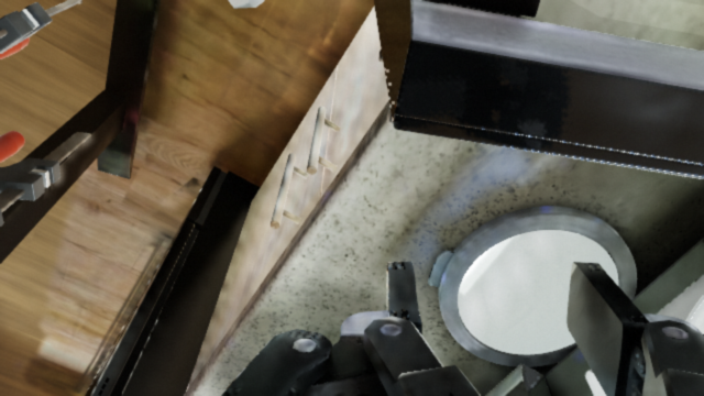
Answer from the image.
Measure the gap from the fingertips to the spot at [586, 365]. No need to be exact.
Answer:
0.43 metres
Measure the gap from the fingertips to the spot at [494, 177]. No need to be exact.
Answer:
0.34 metres
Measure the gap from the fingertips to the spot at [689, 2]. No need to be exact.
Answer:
0.26 metres
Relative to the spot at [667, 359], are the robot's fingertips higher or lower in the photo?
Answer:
higher
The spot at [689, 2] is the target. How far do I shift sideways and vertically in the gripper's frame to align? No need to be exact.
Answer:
0.15 metres right, 0.09 metres up
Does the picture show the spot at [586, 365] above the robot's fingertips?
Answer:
no
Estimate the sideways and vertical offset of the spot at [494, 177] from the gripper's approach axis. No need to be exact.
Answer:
0.07 metres right, 0.05 metres down
